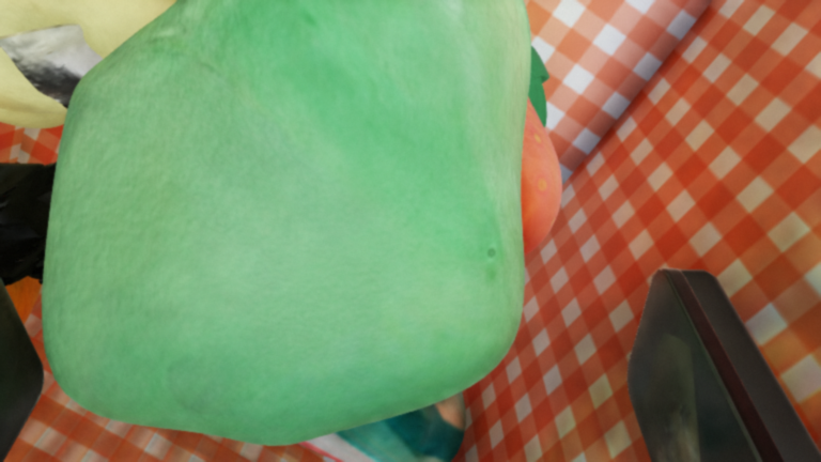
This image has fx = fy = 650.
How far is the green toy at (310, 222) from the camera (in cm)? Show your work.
Actual span ≈ 5.9 cm
Endpoints: (48, 222), (521, 222)
Span in pixels = 521 − 48 = 473 px
Depth = focal length × actual span / span in pixels = 650 × 5.9 / 473 = 8.1 cm
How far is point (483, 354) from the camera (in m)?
0.088
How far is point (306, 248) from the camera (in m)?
0.075
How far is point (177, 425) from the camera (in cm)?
8.5
